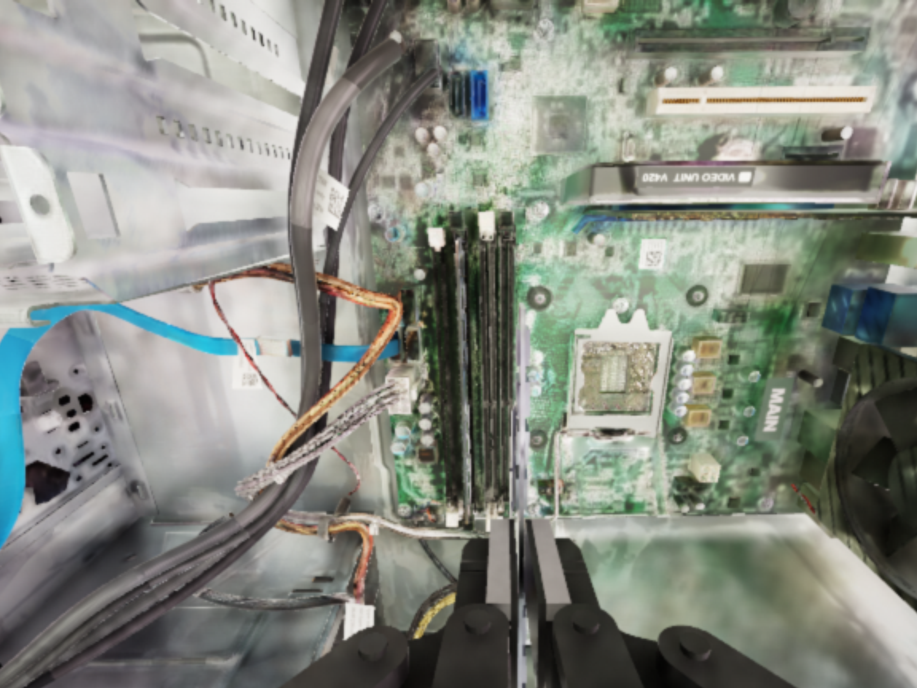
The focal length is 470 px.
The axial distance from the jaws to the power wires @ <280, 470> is 64 mm.
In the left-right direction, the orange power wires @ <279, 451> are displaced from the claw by 95 mm left.
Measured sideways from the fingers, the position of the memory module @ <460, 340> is 21 mm left.
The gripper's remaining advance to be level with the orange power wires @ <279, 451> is 68 mm.
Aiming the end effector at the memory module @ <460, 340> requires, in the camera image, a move up.
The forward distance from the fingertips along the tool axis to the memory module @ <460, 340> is 83 mm.
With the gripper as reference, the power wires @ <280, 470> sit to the left.
